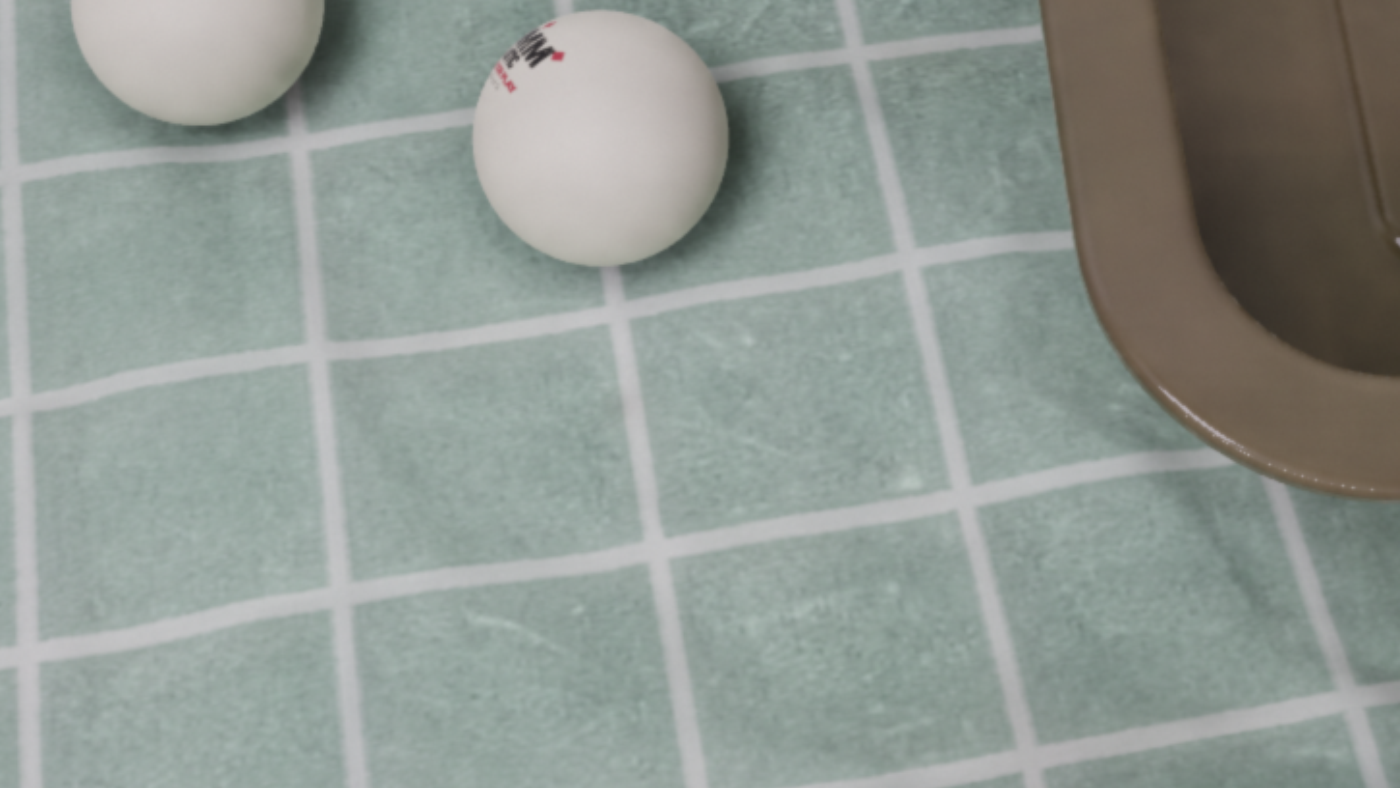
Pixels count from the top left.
Q1. need width of the white table tennis ball at [640, 172]
Use mm. Format: JSON
A1. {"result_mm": 39}

Q2. Quick one: depth of the white table tennis ball at [640, 172], in mm? Format: JSON
A2. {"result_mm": 324}

